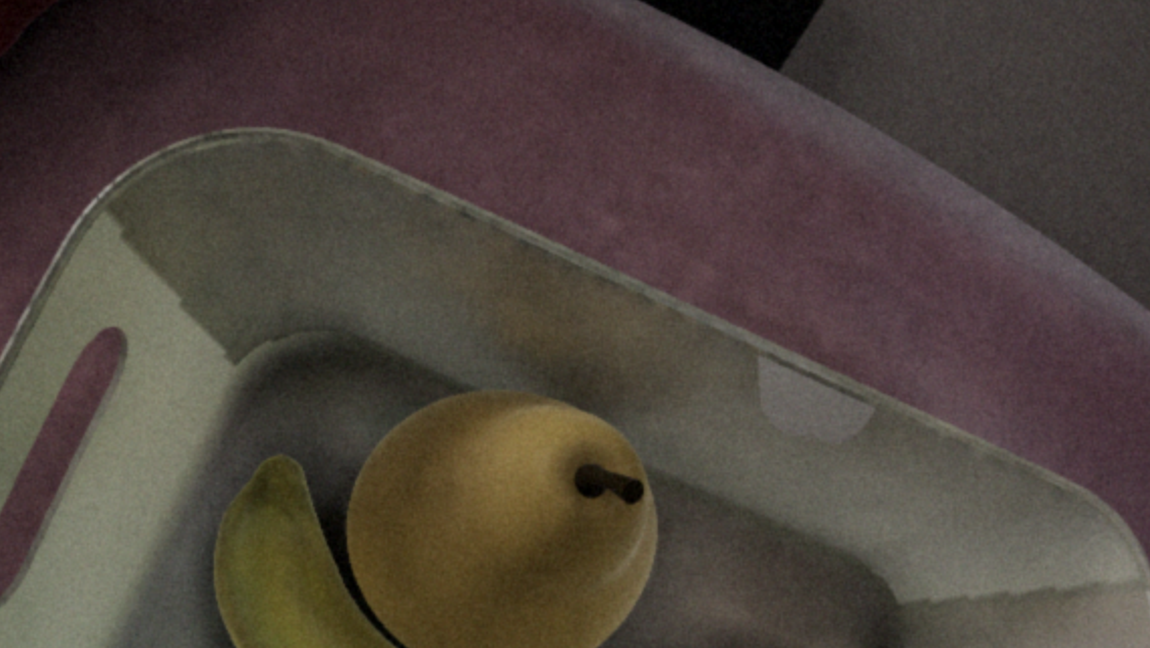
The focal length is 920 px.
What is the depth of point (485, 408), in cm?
19.5
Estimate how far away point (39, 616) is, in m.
0.20
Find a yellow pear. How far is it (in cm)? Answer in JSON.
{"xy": [485, 554], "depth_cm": 17.1}
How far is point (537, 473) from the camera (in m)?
0.16
